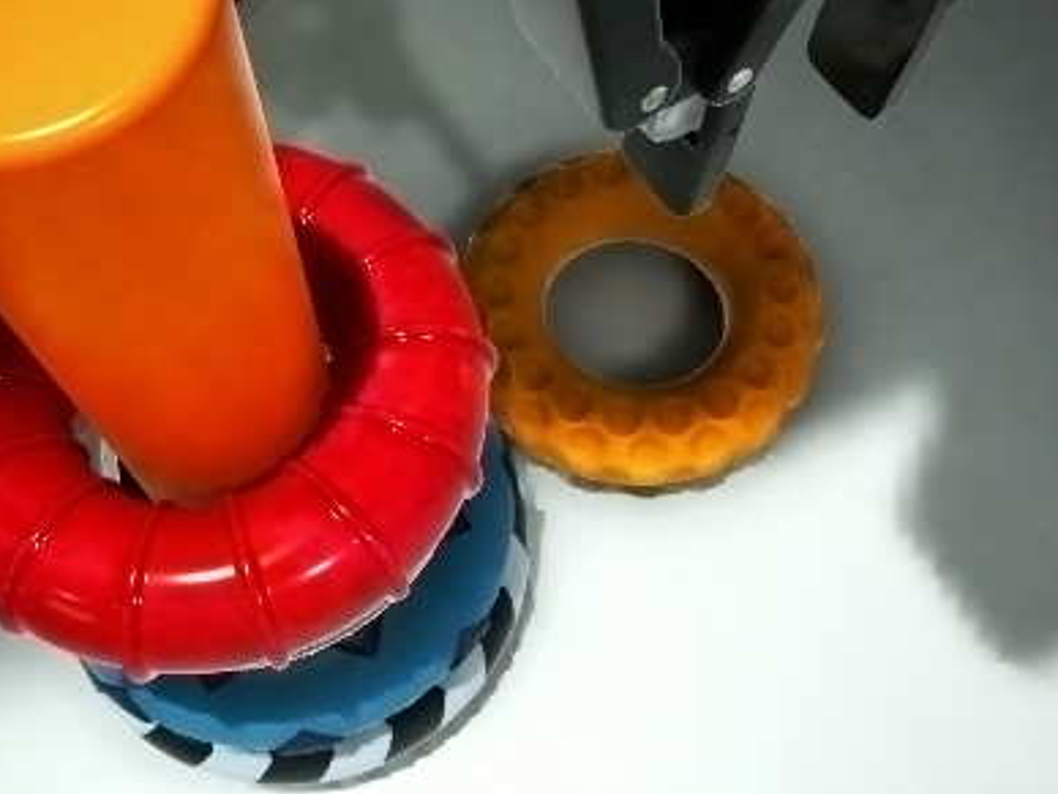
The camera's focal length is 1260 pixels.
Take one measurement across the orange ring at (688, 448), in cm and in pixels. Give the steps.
Physical size ≈ 8.3 cm
Edge pixels: (611, 150), (682, 479)
Size in pixels = √((682 − 611)² + (479 − 150)²) = 337 px
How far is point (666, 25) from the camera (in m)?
0.193
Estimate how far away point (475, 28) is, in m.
0.352
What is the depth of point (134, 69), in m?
0.114
